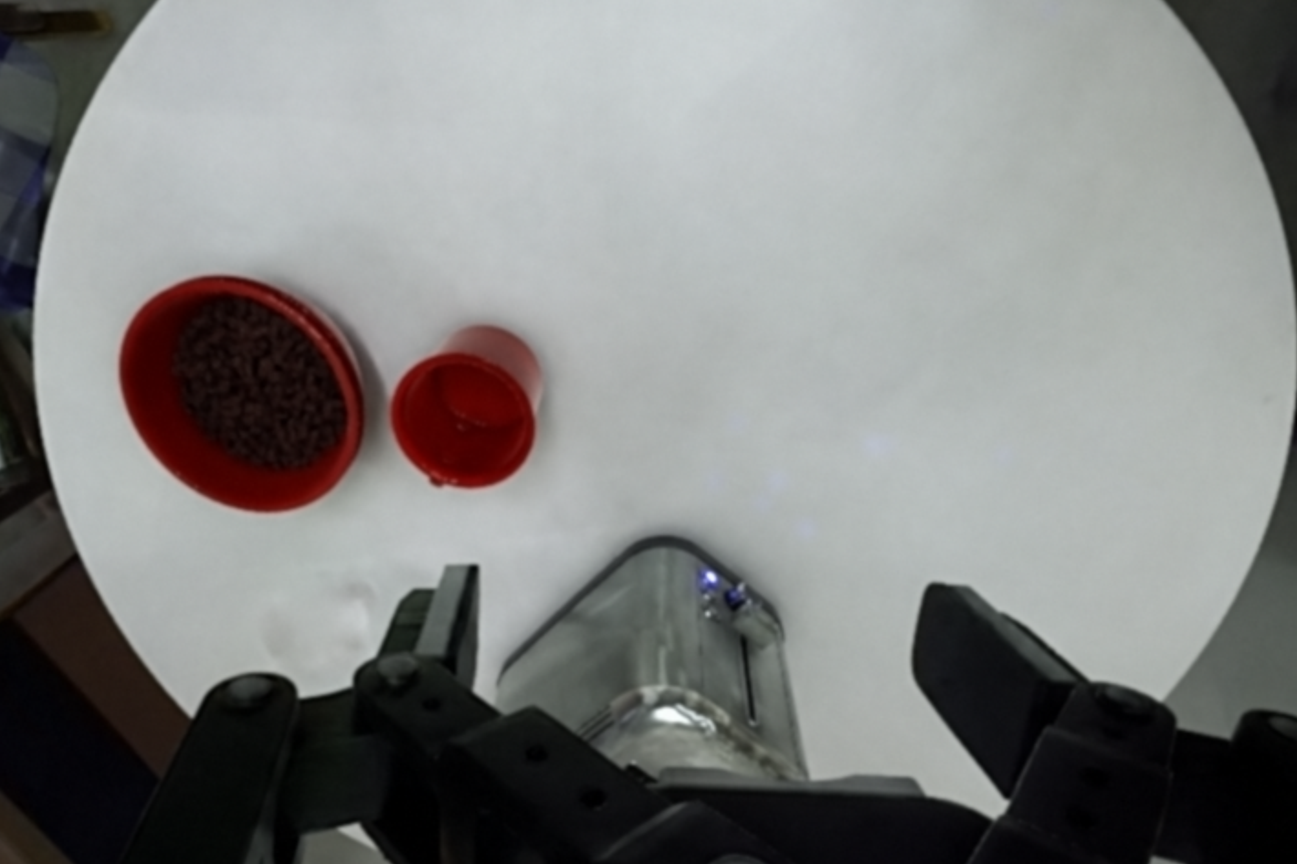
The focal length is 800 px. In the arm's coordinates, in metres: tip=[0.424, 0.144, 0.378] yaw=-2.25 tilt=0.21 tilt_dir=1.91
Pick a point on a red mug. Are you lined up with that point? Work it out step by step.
Red mug: at (463, 397)
Where the gripper would land: (674, 231)
Gap right in the picture ~ -0.137 m
Gap up in the picture ~ -0.125 m
Picture right, in the arm's axes = (cos(yaw), sin(yaw)) = (cos(-2.25), sin(-2.25)) = (-0.628, -0.778)
Picture up, in the arm's axes = (-sin(yaw), cos(yaw)) = (0.778, -0.628)
Move = gap right * picture right + gap up * picture up = -0.137 * (-0.628, -0.778) + (-0.125) * (0.778, -0.628) = (-0.011, 0.185) m
New position = tip + move = (0.424, 0.144) + (-0.011, 0.185) = (0.413, 0.329) m
Distance to move = sqrt((-0.011)**2 + 0.185**2) = 0.185 m
Lined up (within 0.02 m)? 0.185 >= 0.02, so no
